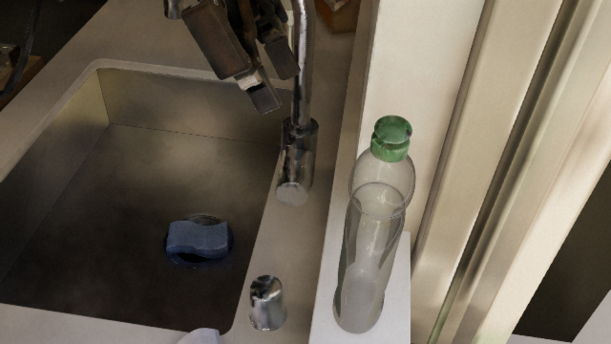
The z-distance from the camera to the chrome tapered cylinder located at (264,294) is 605 millimeters.
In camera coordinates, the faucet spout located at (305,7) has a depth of 633 millimeters.
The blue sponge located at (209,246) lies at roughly 938 millimeters from the camera.
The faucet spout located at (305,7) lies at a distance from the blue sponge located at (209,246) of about 476 millimeters.
